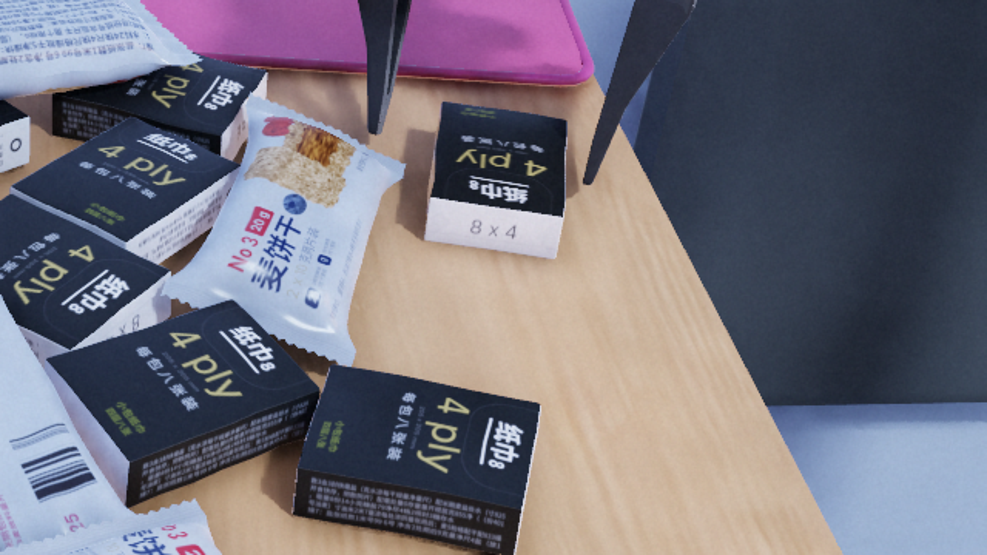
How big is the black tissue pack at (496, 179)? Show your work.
Actual span ≈ 4.8 cm
Edge pixels: (430, 170), (565, 189)
Span in pixels = √((565 − 430)² + (189 − 170)²) = 136 px
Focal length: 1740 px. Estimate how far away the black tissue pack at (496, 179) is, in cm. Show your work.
Depth = focal length × actual span / span in pixels = 1740 × 4.8 / 136 = 61.4 cm
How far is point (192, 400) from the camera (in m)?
0.49
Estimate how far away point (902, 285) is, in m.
1.23
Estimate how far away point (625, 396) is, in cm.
55.4
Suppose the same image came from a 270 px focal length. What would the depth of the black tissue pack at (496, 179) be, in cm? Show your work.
Depth = focal length × actual span / span in pixels = 270 × 4.8 / 136 = 9.5 cm
